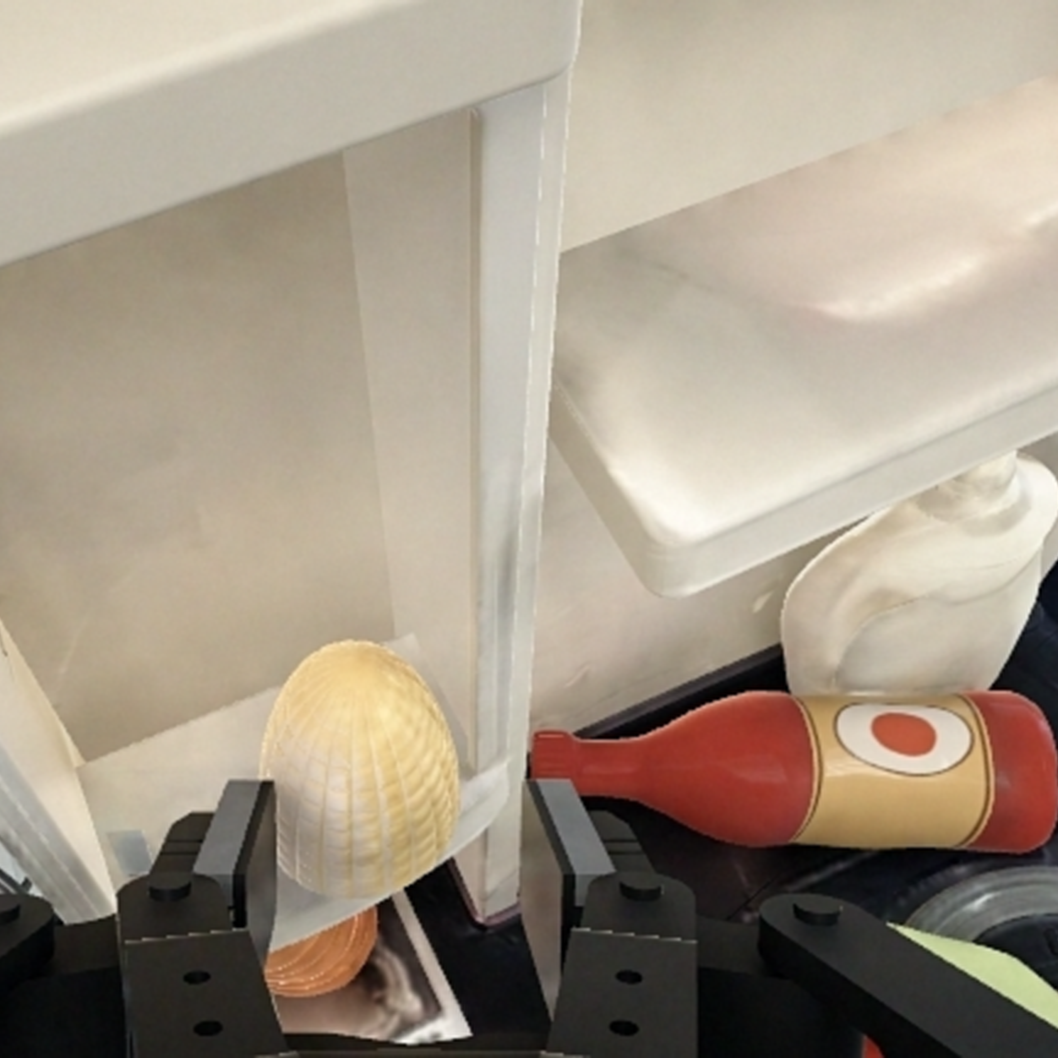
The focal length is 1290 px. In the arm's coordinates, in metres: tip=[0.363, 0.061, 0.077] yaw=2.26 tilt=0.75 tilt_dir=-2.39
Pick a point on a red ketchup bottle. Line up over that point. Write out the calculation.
Red ketchup bottle: at (968, 780)
Going straight down, the gripper lands at: (422, 1029)
Gap right in the image ≈ 0.112 m
Gap up in the image ≈ 0.037 m
Image right, in the arm's axes = (cos(yaw), sin(yaw)) = (cos(2.26), sin(2.26)) = (-0.636, 0.772)
Image up, in the arm's axes = (-sin(yaw), cos(yaw)) = (-0.772, -0.636)
Move = gap right · image right + gap up · image up = 0.112 · (-0.636, 0.772) + 0.037 · (-0.772, -0.636) = (-0.100, 0.063) m
Target = tip + move = (0.363, 0.061) + (-0.100, 0.063) = (0.263, 0.124) m
Length of the move = √((-0.100)² + 0.063²) = 0.118 m
Lined up before moving (within 0.02 m)? 0.118 ≥ 0.02, so no
